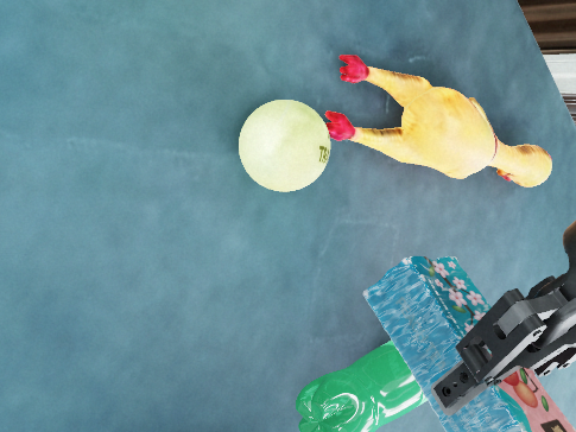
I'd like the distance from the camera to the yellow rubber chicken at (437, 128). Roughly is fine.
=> 56 cm.
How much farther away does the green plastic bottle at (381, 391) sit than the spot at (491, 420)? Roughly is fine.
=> 16 cm.
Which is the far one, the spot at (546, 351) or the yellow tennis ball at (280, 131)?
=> The yellow tennis ball at (280, 131).
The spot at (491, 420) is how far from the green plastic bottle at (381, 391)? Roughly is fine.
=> 17 cm.
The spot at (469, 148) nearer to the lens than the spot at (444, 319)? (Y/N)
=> N.
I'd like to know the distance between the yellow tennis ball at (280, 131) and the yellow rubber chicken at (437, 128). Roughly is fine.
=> 18 cm.
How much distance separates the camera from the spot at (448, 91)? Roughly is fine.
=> 57 cm.
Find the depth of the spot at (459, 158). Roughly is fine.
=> 59 cm.
